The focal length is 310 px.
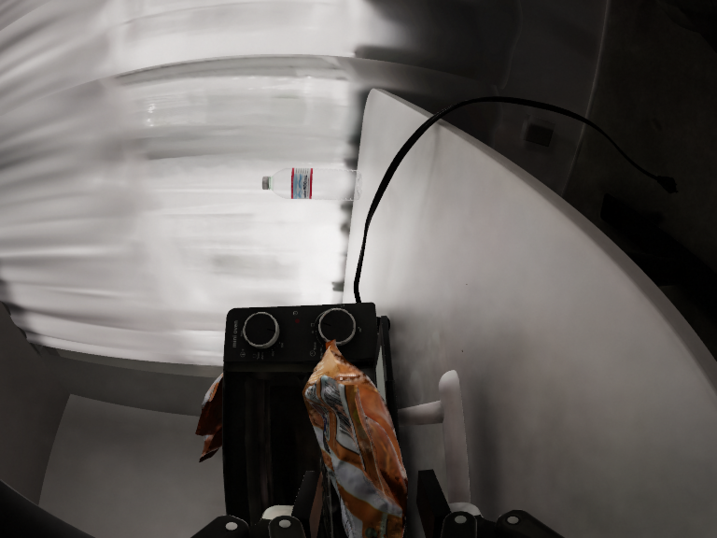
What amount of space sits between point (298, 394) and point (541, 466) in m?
0.46

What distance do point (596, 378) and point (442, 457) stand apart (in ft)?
0.55

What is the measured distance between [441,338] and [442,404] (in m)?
0.08

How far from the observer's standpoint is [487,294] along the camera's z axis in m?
0.17

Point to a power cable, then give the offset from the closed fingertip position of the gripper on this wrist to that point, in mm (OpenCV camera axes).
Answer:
[667, 184], offset (463, -233, 163)

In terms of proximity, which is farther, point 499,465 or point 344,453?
point 499,465

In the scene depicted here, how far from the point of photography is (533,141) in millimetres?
744

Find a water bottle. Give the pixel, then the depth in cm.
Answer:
(287, 178), 54.9 cm

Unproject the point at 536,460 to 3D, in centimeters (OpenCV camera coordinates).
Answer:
(8.5, 9.1, 11.0)

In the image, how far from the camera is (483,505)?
143 mm

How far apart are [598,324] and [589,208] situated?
0.96m

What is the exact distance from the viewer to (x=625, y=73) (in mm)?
527

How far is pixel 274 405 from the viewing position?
48.5 centimetres

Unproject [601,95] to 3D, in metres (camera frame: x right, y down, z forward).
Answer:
(0.758, -0.540, 0.642)

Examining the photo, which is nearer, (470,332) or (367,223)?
(470,332)

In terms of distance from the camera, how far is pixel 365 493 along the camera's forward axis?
101 mm

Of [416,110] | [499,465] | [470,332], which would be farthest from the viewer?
[416,110]

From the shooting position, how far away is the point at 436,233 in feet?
0.80

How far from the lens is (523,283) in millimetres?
137
